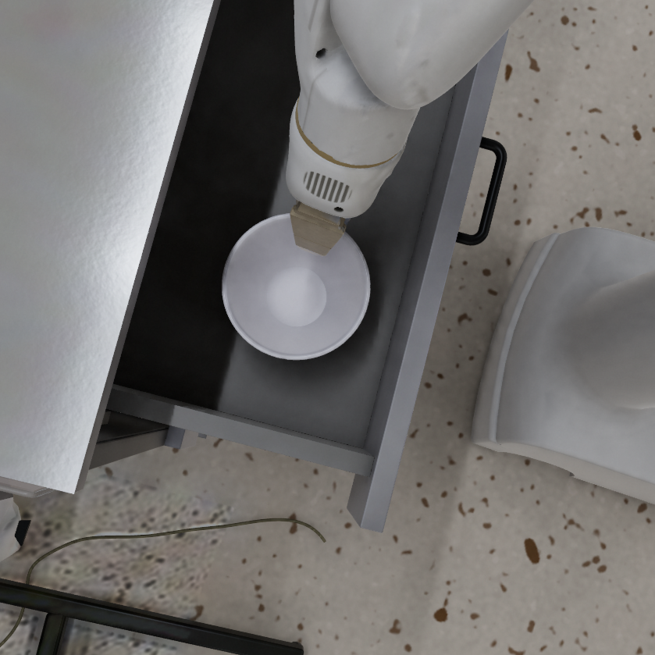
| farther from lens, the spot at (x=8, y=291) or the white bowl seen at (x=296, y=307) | The white bowl seen at (x=296, y=307). |
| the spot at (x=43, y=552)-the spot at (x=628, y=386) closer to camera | The spot at (x=628, y=386). |
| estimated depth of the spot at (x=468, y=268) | 1312 millimetres. |
